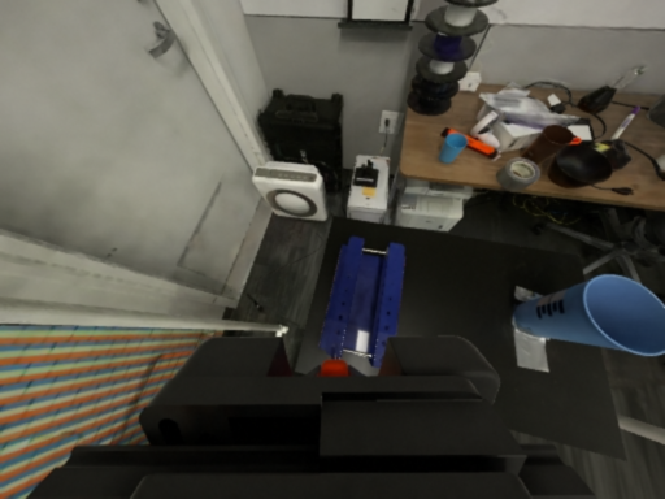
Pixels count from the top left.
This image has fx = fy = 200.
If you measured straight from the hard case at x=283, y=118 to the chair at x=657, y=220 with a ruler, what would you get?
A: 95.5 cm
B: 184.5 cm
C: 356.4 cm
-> B
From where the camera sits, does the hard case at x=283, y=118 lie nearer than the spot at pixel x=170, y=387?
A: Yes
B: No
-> B
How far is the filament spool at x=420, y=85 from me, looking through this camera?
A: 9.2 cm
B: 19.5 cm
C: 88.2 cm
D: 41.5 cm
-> C
